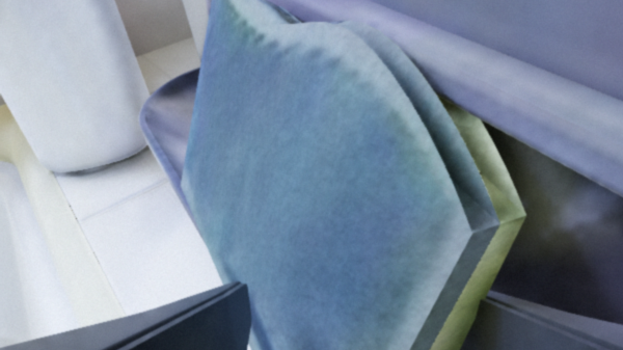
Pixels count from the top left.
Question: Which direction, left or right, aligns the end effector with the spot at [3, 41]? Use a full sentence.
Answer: Compared with the jaws, the spot at [3, 41] is off to the left.

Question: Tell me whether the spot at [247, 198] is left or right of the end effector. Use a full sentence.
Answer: To center on the spot at [247, 198], the arm must translate left.

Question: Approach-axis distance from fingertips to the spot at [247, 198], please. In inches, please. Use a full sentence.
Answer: Looking down the gripper's axis, the fingertips are behind the spot at [247, 198] by 1.2 in.

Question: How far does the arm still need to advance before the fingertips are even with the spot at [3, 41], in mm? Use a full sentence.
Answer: Projected onto the approach axis, the distance from the fingertips to the spot at [3, 41] comes to 156 mm.

